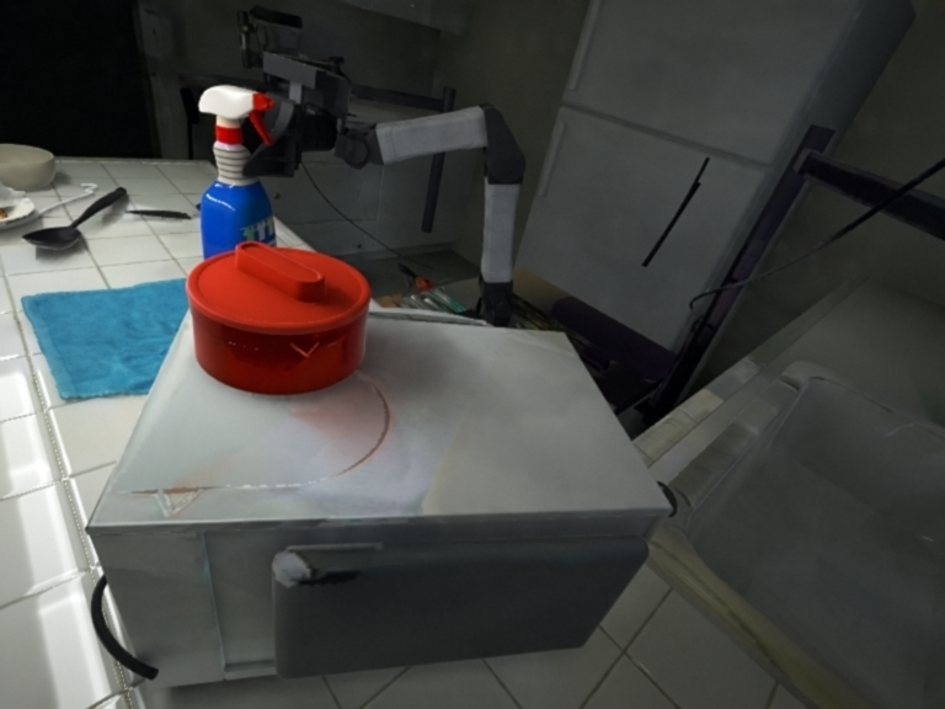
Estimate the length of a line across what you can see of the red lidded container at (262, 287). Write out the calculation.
Physical size ≈ 12.1 cm
Edges: (188, 275), (367, 306)
Size in pixels = √((367 − 188)² + (306 − 275)²) = 182 px
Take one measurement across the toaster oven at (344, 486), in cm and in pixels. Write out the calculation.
Physical size ≈ 33.2 cm
Edges: (95, 504), (647, 466)
Size in pixels = √((647 − 95)² + (504 − 466)²) = 553 px
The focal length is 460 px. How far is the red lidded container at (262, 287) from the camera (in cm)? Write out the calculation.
Distance = focal length × physical size / size in pixels = 460 × 12.1 / 182 = 30.6 cm
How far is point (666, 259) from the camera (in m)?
1.726
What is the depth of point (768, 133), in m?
1.410
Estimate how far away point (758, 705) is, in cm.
41.2
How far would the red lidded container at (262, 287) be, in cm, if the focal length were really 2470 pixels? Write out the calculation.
Distance = focal length × physical size / size in pixels = 2470 × 12.1 / 182 = 164.2 cm
